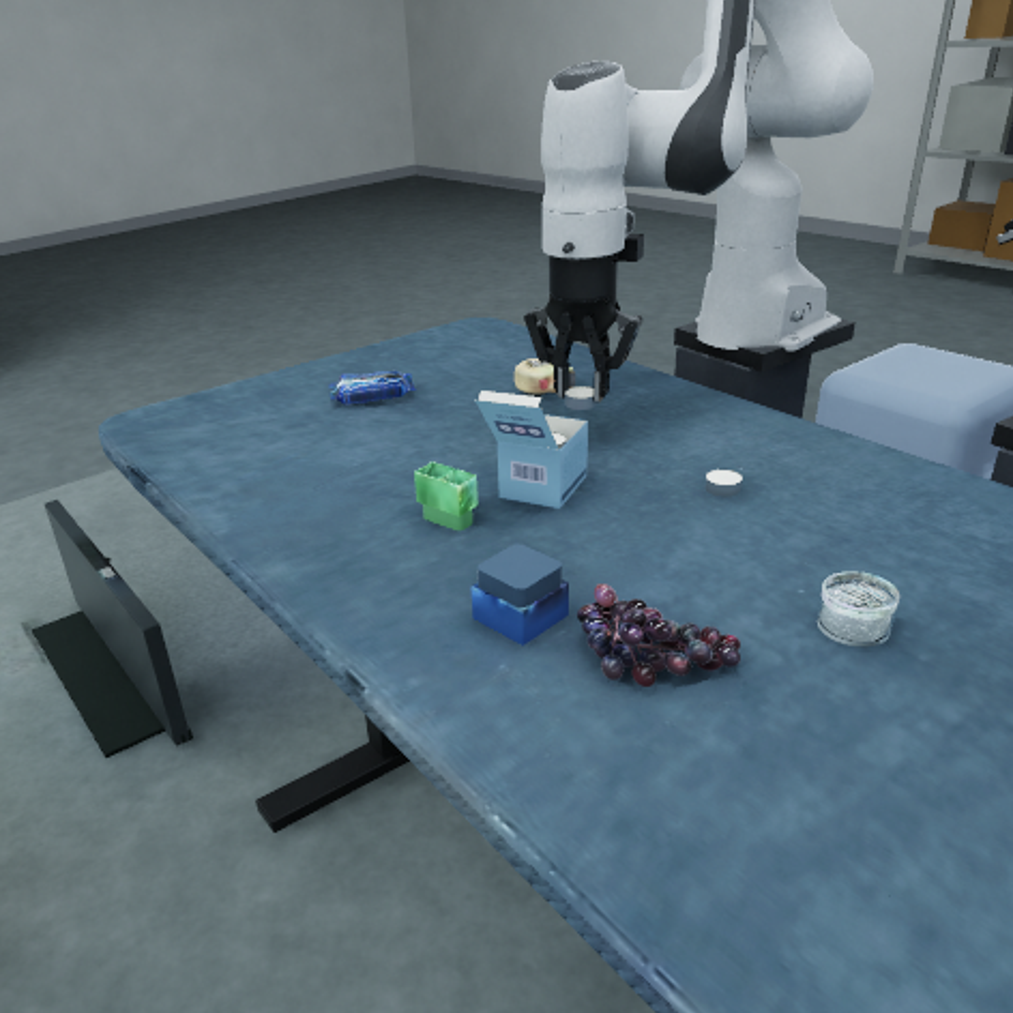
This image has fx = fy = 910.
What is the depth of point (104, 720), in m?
1.914
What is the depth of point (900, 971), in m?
0.514
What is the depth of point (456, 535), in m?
0.970
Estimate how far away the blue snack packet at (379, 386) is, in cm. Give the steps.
True size: about 12.1 cm
Edges: (330, 389), (414, 384)
Size in pixels = sqrt((414 - 330)^2 + (389 - 384)^2) = 84 px
Distance = focal length * true size / size in pixels = 910 * 12.1 / 84 = 131.1 cm
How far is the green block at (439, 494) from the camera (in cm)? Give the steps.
True size: about 6.8 cm
Edges: (416, 487), (476, 505)
Size in pixels = sqrt((476 - 416)^2 + (505 - 487)^2) = 63 px
Distance = focal length * true size / size in pixels = 910 * 6.8 / 63 = 98.2 cm
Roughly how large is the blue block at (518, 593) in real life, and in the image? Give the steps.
True size: about 9.2 cm
Edges: (478, 575), (568, 615)
Size in pixels = sqrt((568 - 478)^2 + (615 - 575)^2) = 98 px
